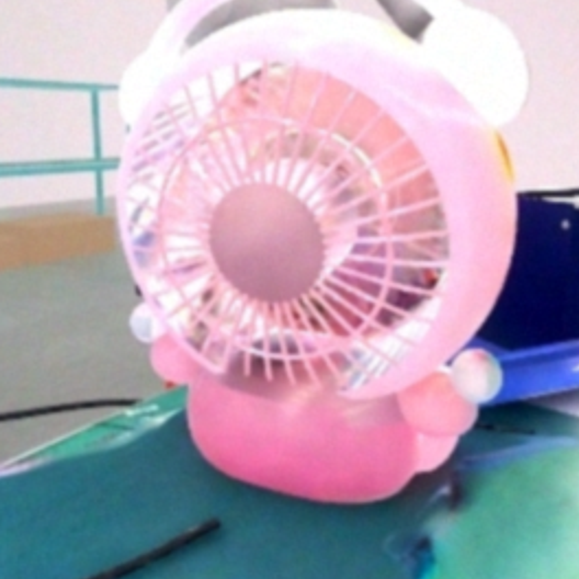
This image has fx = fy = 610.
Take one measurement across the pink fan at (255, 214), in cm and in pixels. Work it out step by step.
Physical size ≈ 21.6 cm
Edge pixels: (116, 201), (514, 240)
Size in the image = √((514 − 116)² + (240 − 201)²) = 400 px
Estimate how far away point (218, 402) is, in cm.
36.1
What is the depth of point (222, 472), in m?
0.374
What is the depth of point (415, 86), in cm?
27.4
